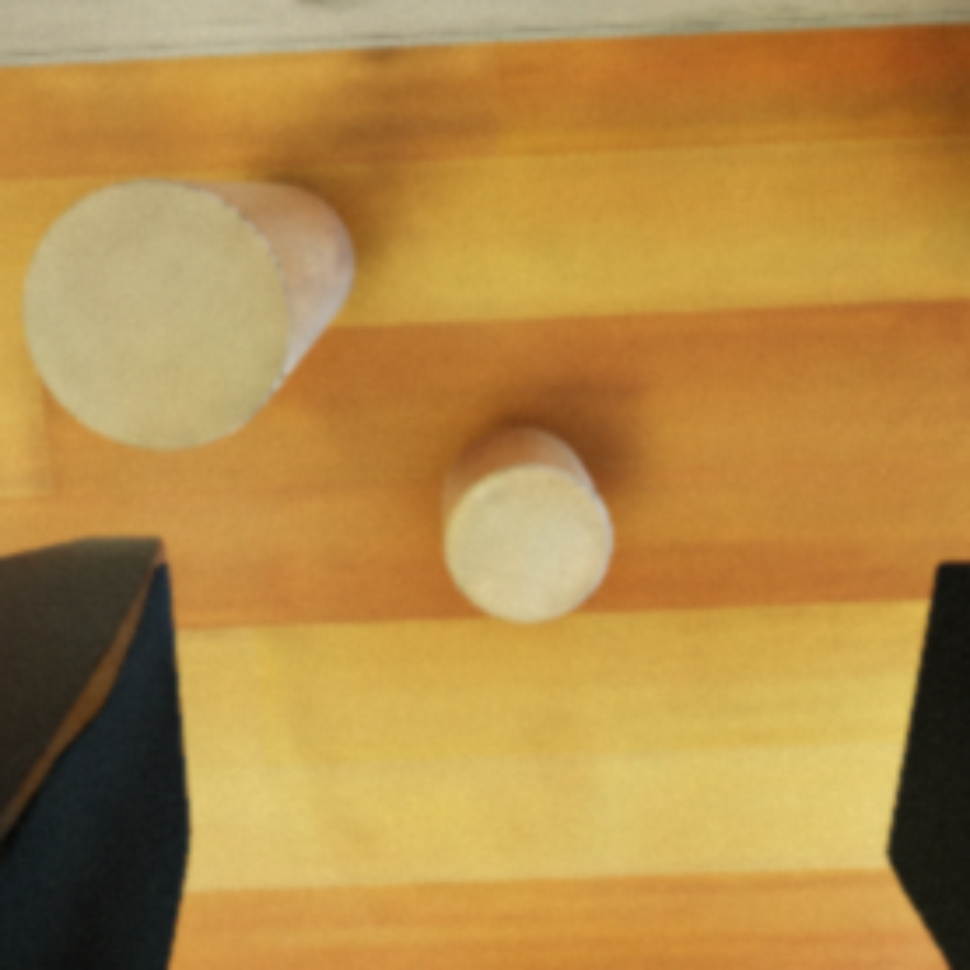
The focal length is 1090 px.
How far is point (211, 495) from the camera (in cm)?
21.3
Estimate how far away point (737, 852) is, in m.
0.23
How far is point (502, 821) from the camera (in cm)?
22.8
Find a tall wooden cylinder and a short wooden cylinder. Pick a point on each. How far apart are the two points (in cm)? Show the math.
Tall wooden cylinder: at (180, 264), depth ≈ 11.4 cm
Short wooden cylinder: at (523, 477), depth ≈ 18.1 cm
Offset in the image plane ≈ 4.9 cm
Depth offset = 18.1 - 11.4 = 6.7 cm
Total distance = sqrt(offset in the image plane^2 + depth offset^2) = sqrt(4.9^2 + 6.7^2) = 8.3 cm
